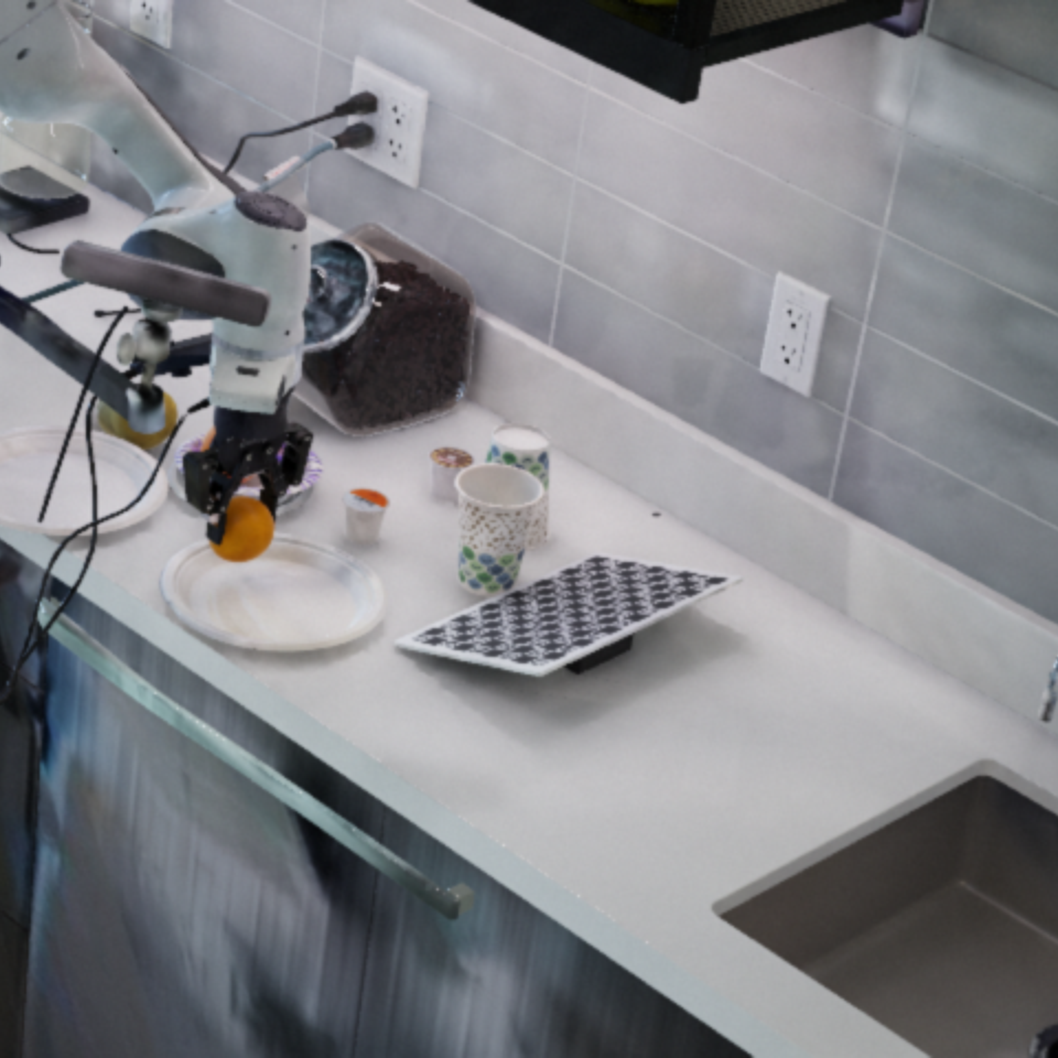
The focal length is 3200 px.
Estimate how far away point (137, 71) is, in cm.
387.3
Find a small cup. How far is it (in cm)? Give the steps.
Location: (358, 510)
Opposite edges: (365, 489), (365, 544)
Size in pixels = 544 - 489 = 55 px
Actual size ≈ 5.7 cm
Distance = focal length · actual size / size in pixels = 3200 · 5.7 / 55 = 331.6 cm
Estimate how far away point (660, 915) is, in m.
2.787
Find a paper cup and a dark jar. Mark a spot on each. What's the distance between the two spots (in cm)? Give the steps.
Paper cup: pixel (486, 521), depth ≈ 316.8 cm
Dark jar: pixel (406, 314), depth ≈ 343.8 cm
Difference in the image plane ≈ 23.9 cm
Depth difference = 343.8 - 316.8 = 27.0 cm
Distance = √(difference in the image plane² + depth difference²) = √(23.9² + 27.0²) = 36.1 cm
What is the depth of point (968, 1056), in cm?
291.1
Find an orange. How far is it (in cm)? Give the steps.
Location: (256, 523)
Opposite edges: (230, 561), (259, 502)
Size in pixels = √((259 - 230)² + (561 - 502)²) = 66 px
Actual size ≈ 6.4 cm
Distance = focal length · actual size / size in pixels = 3200 · 6.4 / 66 = 310.3 cm
